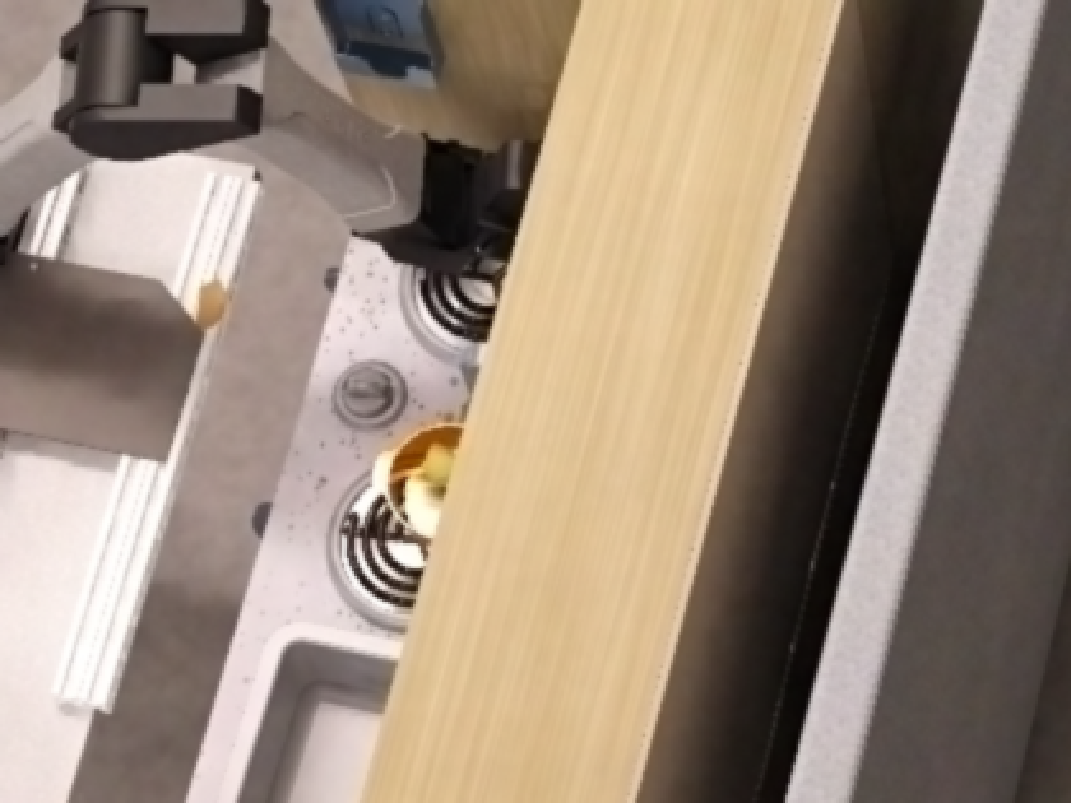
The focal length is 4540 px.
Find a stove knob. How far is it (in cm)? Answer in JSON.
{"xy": [373, 391], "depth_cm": 322.0}
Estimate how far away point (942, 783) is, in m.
3.13
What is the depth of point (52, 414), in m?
3.18
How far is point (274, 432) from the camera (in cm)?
389.9
